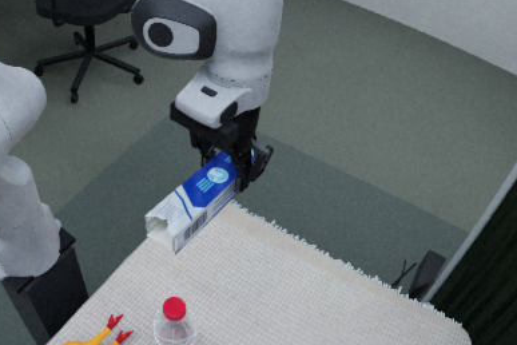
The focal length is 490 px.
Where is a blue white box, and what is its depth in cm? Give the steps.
Pixel: (213, 183)
Edge pixels: (179, 185), (209, 220)
Size in the image = √((209 − 179)² + (220 − 185)²) = 46 px
Physical size ≈ 6.7 cm
Distance from the camera = focal length × physical size ÷ size in the image = 490 × 6.7 ÷ 46 = 71.4 cm
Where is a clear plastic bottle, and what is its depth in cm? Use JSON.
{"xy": [178, 334], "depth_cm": 67.8}
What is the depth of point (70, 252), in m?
0.938
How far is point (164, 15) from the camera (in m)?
0.509
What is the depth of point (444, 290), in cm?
163.1
